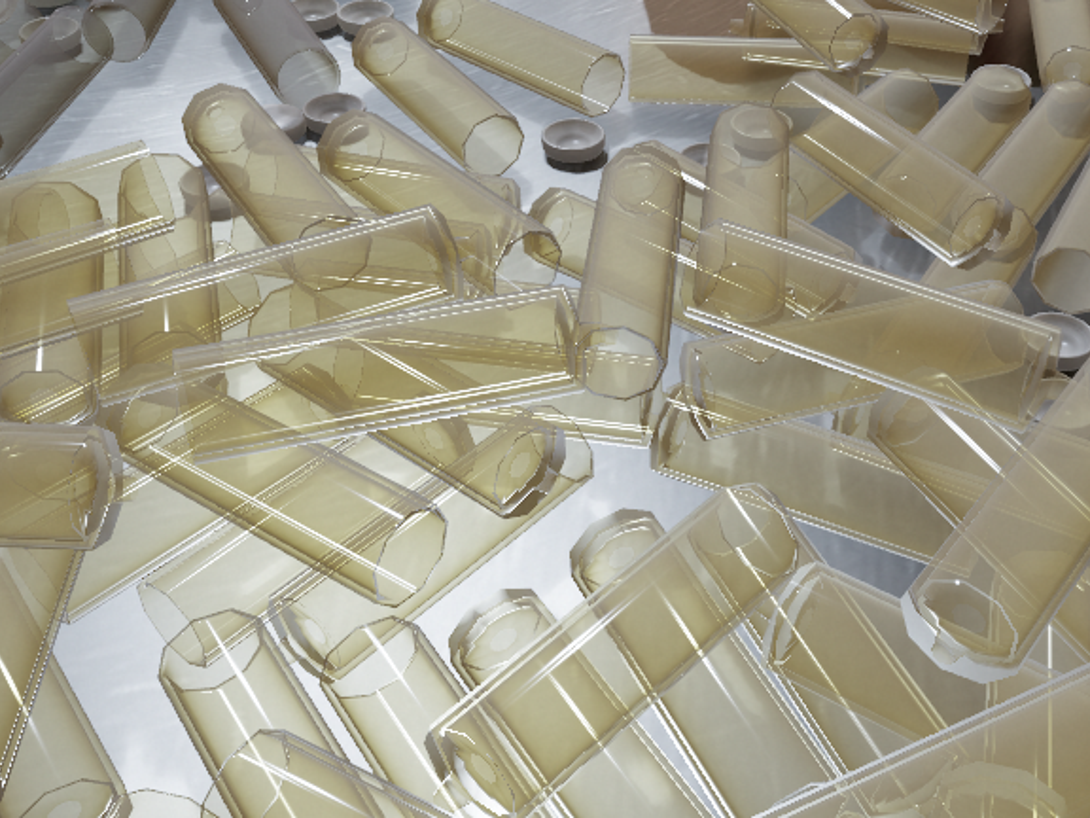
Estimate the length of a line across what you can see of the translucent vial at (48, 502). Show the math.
Real size ~ 1.4 cm
Opposite edges: (47, 549), (52, 424)
Apparent size = sqrt((52 - 47)**2 + (549 - 424)**2) = 125 px
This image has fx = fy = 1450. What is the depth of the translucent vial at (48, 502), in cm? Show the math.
Depth = focal length * real size / apparent size = 1450 * 1.4 / 125 = 16.2 cm
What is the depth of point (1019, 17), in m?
0.348
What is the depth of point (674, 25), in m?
0.341
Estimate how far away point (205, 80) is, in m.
0.316
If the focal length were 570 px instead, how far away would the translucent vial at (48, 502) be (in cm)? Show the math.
Depth = focal length * real size / apparent size = 570 * 1.4 / 125 = 6.4 cm
